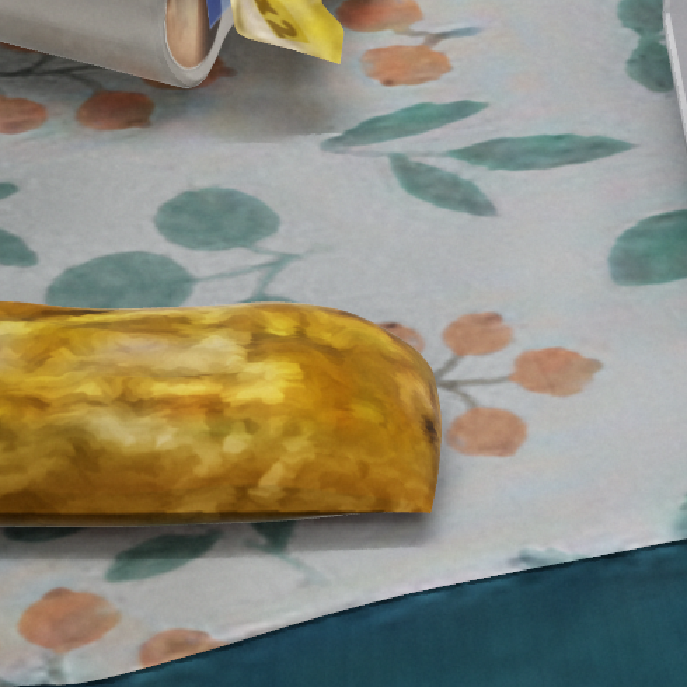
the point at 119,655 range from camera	74 centimetres
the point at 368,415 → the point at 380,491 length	2 centimetres
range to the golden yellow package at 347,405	77 centimetres
